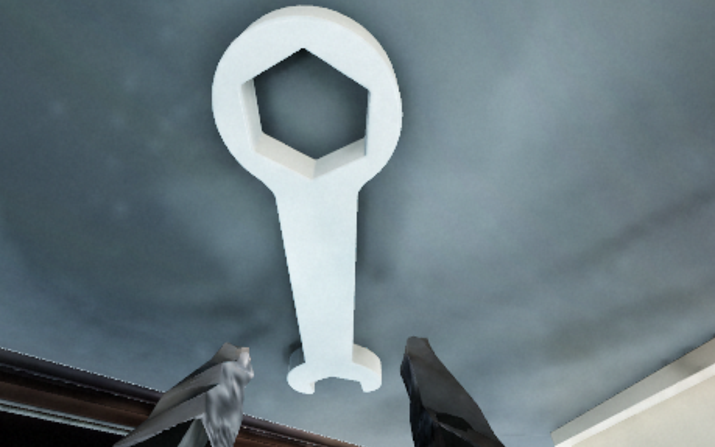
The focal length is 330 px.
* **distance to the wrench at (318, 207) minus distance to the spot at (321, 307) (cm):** -3.0
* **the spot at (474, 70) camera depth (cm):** 6.7
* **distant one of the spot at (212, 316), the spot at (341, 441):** spot at (341, 441)
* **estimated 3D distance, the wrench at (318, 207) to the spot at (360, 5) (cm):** 4.3
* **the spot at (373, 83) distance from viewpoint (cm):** 5.9
